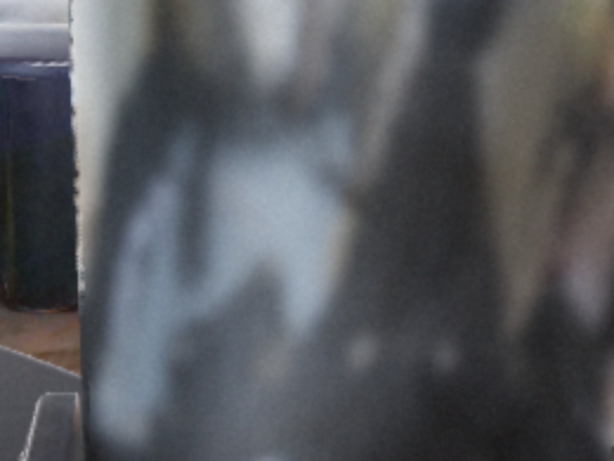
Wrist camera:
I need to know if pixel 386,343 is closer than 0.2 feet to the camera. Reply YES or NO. NO
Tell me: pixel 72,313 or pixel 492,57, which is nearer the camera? pixel 492,57
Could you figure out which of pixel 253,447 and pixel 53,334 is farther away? pixel 53,334
